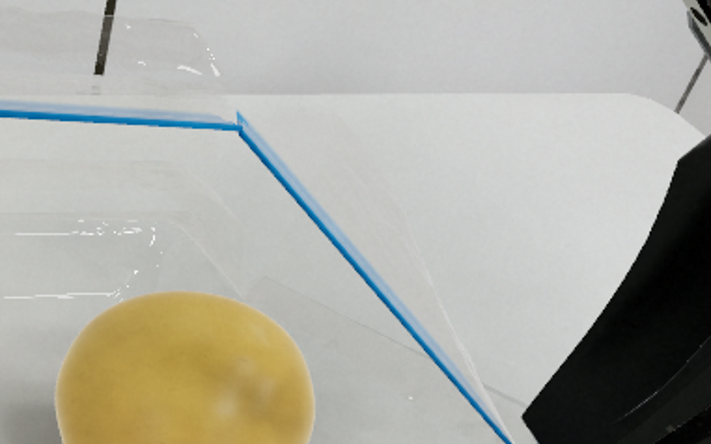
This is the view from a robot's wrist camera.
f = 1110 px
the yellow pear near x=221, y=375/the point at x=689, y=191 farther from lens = the yellow pear near x=221, y=375
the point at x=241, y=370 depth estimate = 29.0 centimeters
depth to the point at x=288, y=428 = 29.8 centimeters
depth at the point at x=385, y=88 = 62.2 centimeters
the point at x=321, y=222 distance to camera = 20.2 centimeters
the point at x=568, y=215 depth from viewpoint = 56.7 centimeters
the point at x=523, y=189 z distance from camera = 57.6 centimeters
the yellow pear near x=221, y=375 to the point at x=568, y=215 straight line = 31.5 centimeters
